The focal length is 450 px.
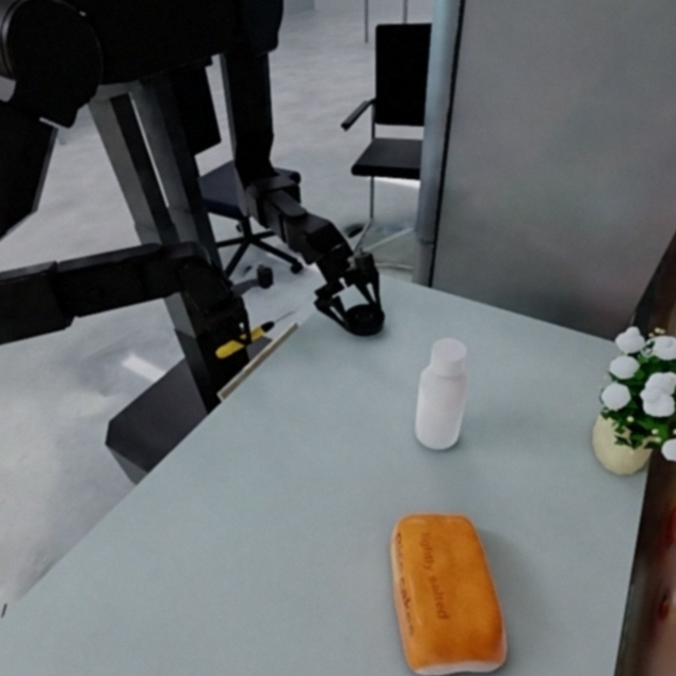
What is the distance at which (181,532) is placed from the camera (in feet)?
1.952

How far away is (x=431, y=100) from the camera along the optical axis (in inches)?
40.31

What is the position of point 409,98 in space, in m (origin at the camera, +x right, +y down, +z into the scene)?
(0.357, -1.190, 2.271)

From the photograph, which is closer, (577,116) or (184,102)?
(577,116)

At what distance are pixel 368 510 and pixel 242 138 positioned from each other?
77.6 cm

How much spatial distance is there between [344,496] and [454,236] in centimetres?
81.6

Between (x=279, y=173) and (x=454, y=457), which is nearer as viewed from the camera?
(x=454, y=457)

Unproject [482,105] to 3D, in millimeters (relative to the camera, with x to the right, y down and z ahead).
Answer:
(310, -499, 980)

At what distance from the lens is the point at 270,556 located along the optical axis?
0.566 metres

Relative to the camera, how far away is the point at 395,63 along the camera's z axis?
2.193 m

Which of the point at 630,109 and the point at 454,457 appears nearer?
the point at 454,457

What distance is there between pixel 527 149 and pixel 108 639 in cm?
112.2

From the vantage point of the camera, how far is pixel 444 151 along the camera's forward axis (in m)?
1.083

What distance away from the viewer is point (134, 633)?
507 millimetres

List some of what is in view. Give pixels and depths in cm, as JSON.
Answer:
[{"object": "black ring", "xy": [361, 327], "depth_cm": 84.7}, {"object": "potted white flowers", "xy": [646, 406], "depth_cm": 51.7}, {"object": "orange packet", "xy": [432, 565], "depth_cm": 47.9}]

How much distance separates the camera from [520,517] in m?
0.586

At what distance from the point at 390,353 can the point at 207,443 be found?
357 millimetres

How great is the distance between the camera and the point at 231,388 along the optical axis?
1.069 m
